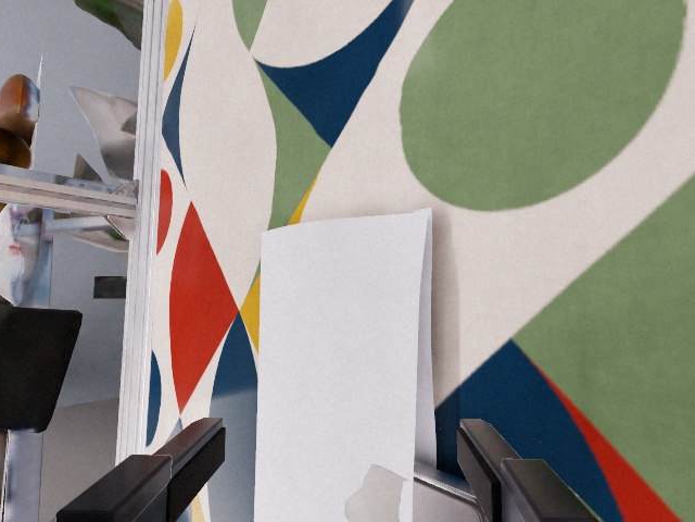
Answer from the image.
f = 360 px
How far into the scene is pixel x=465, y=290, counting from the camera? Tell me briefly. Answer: 166 mm, roughly.
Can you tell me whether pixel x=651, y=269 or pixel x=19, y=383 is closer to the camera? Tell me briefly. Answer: Closer: pixel x=651, y=269
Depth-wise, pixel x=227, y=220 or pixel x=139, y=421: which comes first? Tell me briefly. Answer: Closer: pixel x=227, y=220
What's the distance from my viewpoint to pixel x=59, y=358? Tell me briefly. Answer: I'd say 680 mm.
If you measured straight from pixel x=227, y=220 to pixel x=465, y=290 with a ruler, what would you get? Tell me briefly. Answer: I get 250 mm.
